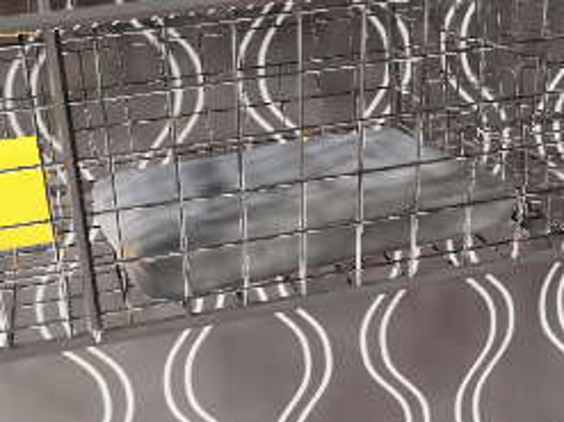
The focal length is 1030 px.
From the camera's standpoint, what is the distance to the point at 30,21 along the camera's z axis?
0.596 ft

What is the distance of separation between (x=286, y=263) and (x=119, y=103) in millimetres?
154

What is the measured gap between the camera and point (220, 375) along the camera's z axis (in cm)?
41.3

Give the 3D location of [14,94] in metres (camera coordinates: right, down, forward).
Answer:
(-0.094, -0.041, 0.361)

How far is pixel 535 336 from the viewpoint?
0.448 m

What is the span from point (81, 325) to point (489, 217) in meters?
0.192

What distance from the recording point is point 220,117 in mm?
383

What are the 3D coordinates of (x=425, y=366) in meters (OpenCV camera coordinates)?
(0.061, 0.065, 0.437)

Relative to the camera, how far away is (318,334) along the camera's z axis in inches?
16.52

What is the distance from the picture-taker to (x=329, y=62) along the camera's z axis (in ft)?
1.275

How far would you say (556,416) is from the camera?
46.3 cm

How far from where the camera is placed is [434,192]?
0.826ft

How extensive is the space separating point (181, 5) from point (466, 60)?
0.237 meters

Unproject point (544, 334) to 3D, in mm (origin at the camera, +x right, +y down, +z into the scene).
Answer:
(114, 53, 449)

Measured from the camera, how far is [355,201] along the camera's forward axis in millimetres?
250
